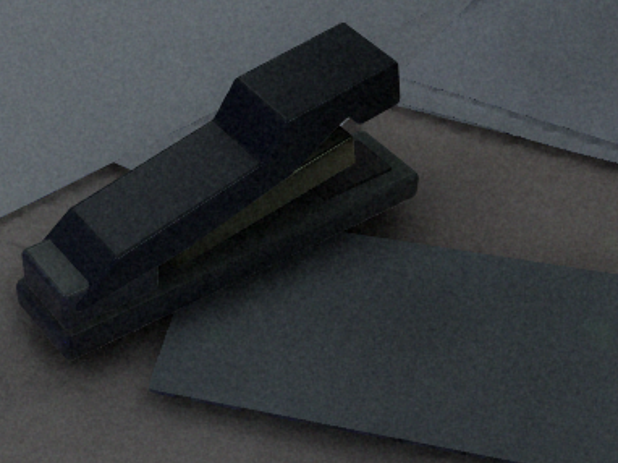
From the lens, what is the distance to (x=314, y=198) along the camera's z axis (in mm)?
472

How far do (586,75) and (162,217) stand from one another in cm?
20.6

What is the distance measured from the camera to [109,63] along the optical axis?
0.545 m

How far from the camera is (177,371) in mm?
428

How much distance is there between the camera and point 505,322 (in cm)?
45.1

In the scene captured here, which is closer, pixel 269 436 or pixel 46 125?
pixel 269 436

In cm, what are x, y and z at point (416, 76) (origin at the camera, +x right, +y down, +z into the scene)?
(4.1, -5.9, 54.9)

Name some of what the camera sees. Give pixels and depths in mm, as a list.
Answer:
- grey stapler (203,245): 444 mm
- grey flat plate (423,347): 441 mm

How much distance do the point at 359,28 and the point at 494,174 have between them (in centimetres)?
9.3

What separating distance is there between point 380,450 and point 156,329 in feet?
0.266

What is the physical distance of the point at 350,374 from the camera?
1.415 ft

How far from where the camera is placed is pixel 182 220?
426mm

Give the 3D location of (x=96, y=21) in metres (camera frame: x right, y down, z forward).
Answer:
(-0.082, -0.081, 0.566)

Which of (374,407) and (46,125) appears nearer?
(374,407)

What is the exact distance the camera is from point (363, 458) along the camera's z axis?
1.362ft

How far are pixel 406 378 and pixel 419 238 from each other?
0.227 feet

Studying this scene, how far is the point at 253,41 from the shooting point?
1.836 feet
